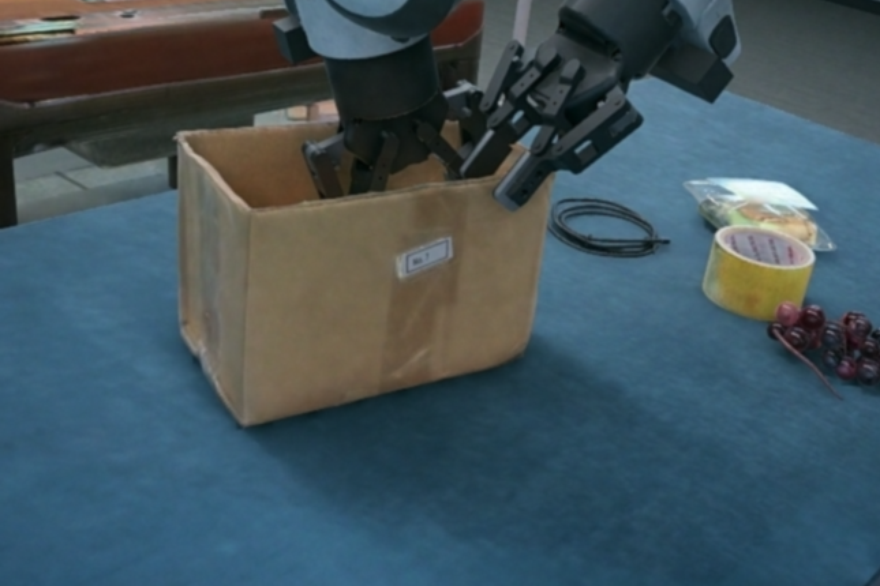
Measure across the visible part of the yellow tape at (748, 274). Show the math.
Actual size ≈ 9.0 cm
Opposite edges: (708, 260), (807, 285)
Apparent size = √((807 − 708)² + (285 − 260)²) = 102 px
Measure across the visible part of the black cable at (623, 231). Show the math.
Actual size ≈ 11.9 cm
Opposite edges: (551, 217), (669, 241)
Apparent size = √((669 − 551)² + (241 − 217)²) = 120 px
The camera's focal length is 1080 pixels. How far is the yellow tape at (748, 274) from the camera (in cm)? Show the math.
Distance = focal length × actual size ÷ apparent size = 1080 × 9.0 ÷ 102 = 95.3 cm
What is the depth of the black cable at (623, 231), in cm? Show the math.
Distance = focal length × actual size ÷ apparent size = 1080 × 11.9 ÷ 120 = 107.1 cm
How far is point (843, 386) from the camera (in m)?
0.880
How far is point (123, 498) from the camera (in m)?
0.634
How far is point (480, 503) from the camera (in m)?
0.678
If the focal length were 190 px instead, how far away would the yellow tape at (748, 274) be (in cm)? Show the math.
Distance = focal length × actual size ÷ apparent size = 190 × 9.0 ÷ 102 = 16.8 cm
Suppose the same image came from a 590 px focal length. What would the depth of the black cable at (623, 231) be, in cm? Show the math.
Distance = focal length × actual size ÷ apparent size = 590 × 11.9 ÷ 120 = 58.5 cm
